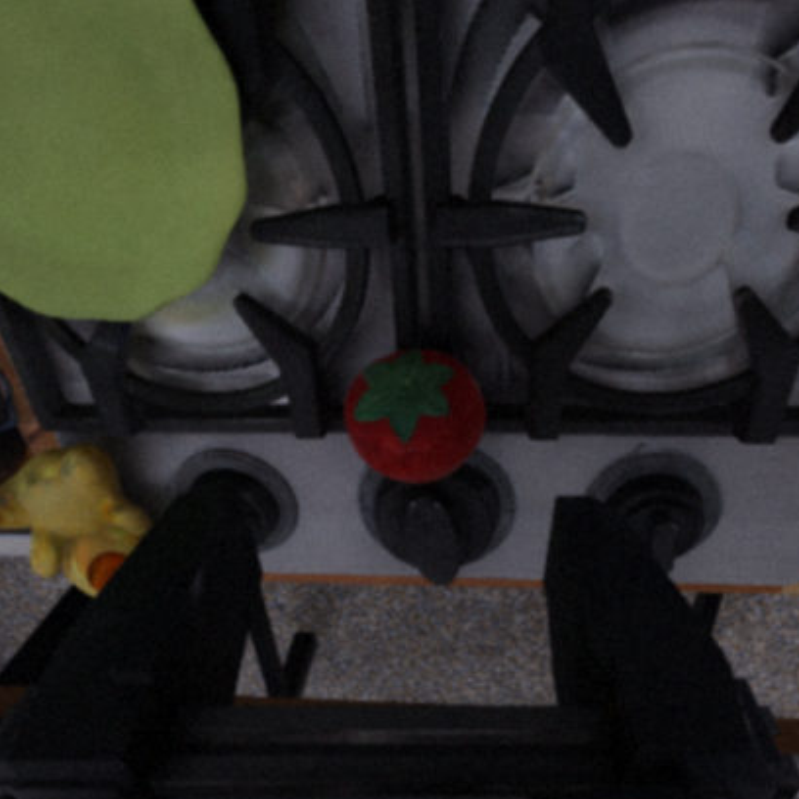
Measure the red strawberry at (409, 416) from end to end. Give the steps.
True span ≈ 3.9 cm
Opposite edges: (345, 416), (485, 416)
Apparent span = 485 - 345 = 140 px
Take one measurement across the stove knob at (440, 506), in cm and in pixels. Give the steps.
True span ≈ 4.6 cm
Opposite edges: (393, 554), (477, 470)
Apparent span = √((477 - 393)² + (554 - 470)²) = 119 px
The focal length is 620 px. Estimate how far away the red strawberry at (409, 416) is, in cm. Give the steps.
Depth = focal length · true span / apparent span = 620 · 3.9 / 140 = 17.3 cm
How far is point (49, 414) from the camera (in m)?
0.213
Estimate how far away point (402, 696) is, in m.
1.154
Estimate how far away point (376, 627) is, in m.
1.059
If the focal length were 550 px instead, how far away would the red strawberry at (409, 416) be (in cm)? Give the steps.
Depth = focal length · true span / apparent span = 550 · 3.9 / 140 = 15.3 cm
